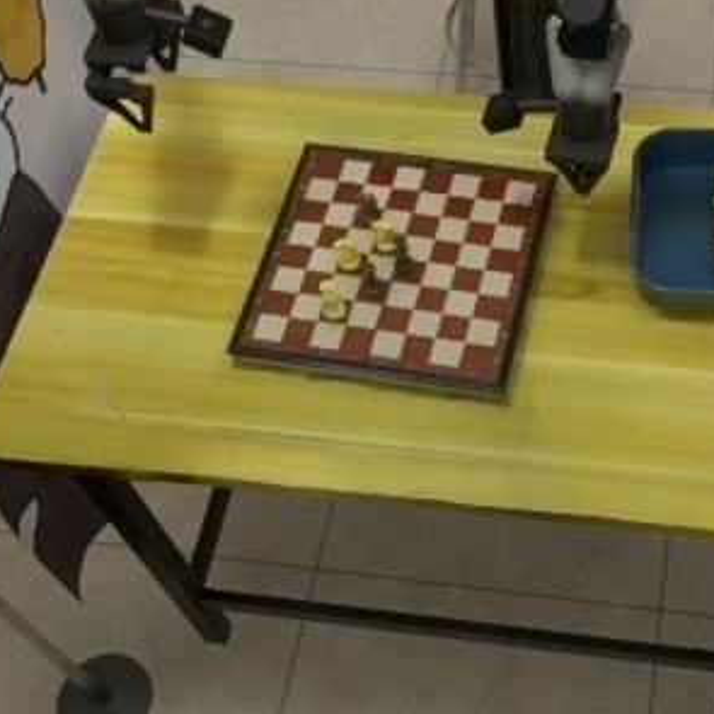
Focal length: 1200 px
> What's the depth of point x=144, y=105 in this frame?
1.32 meters
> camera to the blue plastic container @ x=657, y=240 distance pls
1.44 meters
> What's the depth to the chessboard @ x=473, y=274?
1.43 meters
